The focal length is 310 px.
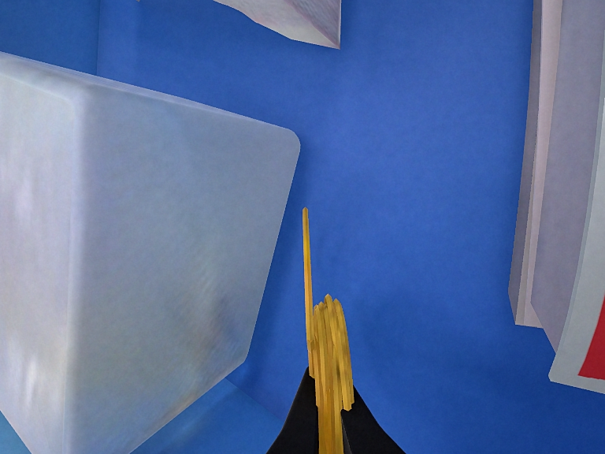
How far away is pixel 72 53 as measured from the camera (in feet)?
0.673

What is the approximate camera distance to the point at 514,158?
111 mm

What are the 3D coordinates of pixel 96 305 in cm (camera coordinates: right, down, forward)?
(-5.6, 2.1, 8.4)

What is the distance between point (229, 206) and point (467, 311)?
102 millimetres

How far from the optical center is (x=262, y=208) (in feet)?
0.446

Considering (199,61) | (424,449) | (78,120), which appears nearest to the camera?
(78,120)

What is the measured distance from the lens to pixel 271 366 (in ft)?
0.591

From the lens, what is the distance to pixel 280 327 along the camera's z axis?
0.173 meters

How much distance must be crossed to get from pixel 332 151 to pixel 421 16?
0.061 m

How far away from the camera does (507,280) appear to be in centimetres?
11.7

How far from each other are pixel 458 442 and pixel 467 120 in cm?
13.3

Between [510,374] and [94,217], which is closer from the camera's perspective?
[94,217]

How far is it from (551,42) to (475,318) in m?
0.095

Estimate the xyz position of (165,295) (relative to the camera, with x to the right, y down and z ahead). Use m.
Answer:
(-0.046, 0.023, 0.105)

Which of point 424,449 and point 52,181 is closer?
point 52,181

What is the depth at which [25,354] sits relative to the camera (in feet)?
0.335

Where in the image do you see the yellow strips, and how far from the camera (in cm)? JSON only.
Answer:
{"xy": [335, 386], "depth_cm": 7.6}

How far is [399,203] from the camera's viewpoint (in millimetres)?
132
